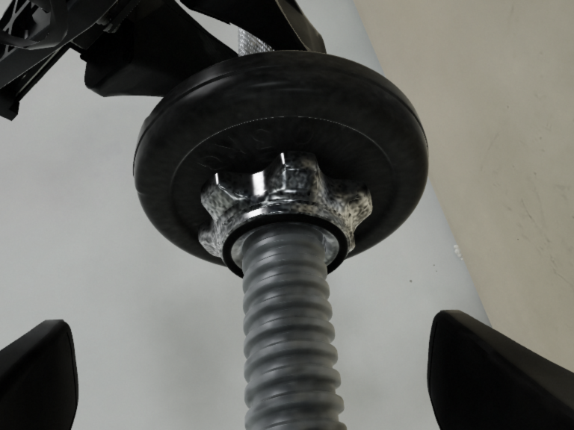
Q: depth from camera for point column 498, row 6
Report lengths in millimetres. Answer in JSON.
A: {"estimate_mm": 425}
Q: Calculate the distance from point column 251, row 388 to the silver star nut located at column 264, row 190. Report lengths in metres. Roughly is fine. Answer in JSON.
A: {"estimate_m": 0.05}
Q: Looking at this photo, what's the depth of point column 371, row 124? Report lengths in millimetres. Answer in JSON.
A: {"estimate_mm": 148}
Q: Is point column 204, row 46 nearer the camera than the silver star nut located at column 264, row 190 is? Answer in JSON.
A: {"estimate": false}
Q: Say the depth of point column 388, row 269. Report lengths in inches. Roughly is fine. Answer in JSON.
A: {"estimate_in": 24}
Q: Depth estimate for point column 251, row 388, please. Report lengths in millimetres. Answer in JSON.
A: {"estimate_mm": 130}
